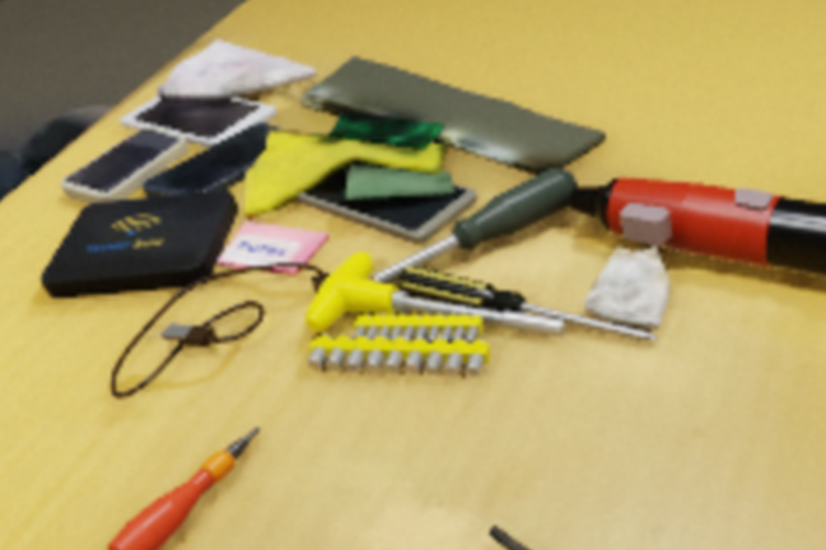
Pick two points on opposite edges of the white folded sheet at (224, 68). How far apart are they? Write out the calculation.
Real size ≈ 12.4 cm
Edge pixels: (172, 72), (297, 63)
Size in pixels = sqrt((297 - 172)^2 + (72 - 63)^2) = 125 px
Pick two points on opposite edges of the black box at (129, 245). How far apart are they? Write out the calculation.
Real size ≈ 13.1 cm
Edge pixels: (52, 253), (226, 236)
Size in pixels = sqrt((226 - 52)^2 + (253 - 236)^2) = 175 px
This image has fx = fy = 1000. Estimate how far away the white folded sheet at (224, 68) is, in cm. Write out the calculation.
Depth = focal length * real size / size in pixels = 1000 * 12.4 / 125 = 99.2 cm
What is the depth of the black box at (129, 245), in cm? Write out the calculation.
Depth = focal length * real size / size in pixels = 1000 * 13.1 / 175 = 74.9 cm
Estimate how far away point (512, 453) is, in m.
0.54
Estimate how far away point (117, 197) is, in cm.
81.7
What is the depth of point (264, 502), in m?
0.54
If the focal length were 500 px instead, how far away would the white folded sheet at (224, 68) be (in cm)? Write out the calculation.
Depth = focal length * real size / size in pixels = 500 * 12.4 / 125 = 49.6 cm
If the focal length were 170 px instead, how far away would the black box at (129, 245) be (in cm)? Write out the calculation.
Depth = focal length * real size / size in pixels = 170 * 13.1 / 175 = 12.7 cm
